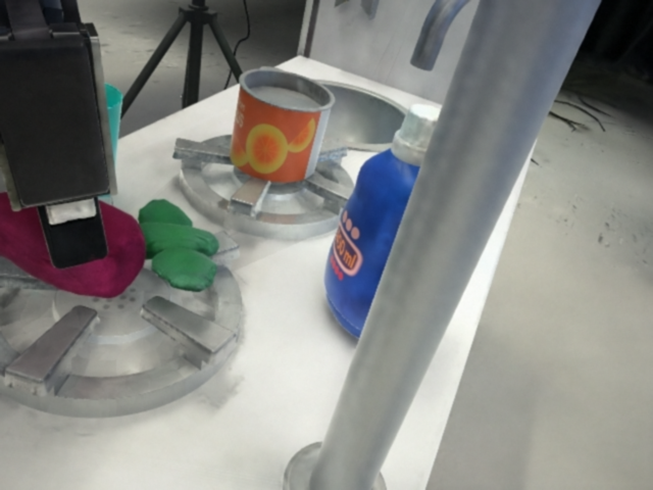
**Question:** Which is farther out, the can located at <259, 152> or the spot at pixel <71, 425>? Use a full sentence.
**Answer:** Measured from the camera, the farther of the can located at <259, 152> and the spot at pixel <71, 425> is the can located at <259, 152>.

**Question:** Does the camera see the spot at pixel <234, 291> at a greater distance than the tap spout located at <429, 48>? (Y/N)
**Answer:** N

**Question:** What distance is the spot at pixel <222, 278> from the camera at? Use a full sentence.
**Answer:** The camera is separated from the spot at pixel <222, 278> by 32 centimetres.

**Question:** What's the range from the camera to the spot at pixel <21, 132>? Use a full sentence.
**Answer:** From the viewpoint of this photo, the spot at pixel <21, 132> is 17 centimetres away.

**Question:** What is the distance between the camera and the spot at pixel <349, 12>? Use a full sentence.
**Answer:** The distance from the camera to the spot at pixel <349, 12> comes out to 66 centimetres.

